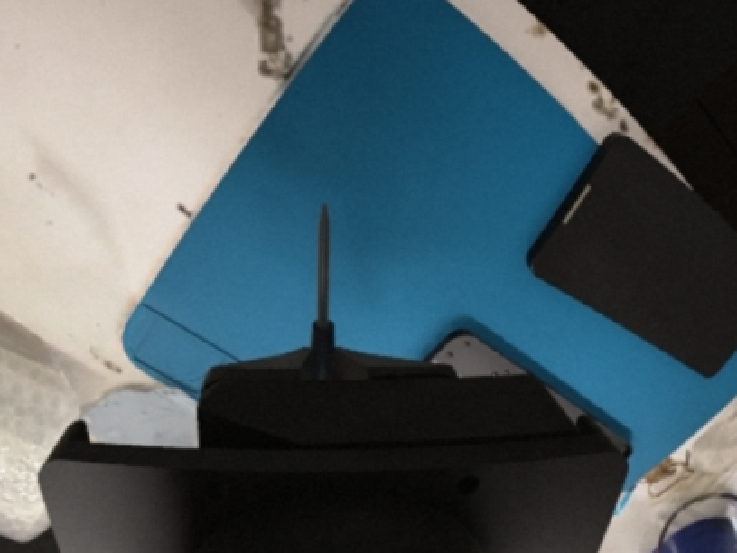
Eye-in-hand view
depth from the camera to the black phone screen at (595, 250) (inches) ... 8.7
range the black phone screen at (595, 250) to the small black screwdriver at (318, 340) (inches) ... 4.9
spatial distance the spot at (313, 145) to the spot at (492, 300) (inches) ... 4.0
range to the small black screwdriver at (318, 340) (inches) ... 6.8
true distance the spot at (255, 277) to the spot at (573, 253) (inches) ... 5.2
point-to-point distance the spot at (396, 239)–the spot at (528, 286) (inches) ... 2.5
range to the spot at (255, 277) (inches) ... 8.8
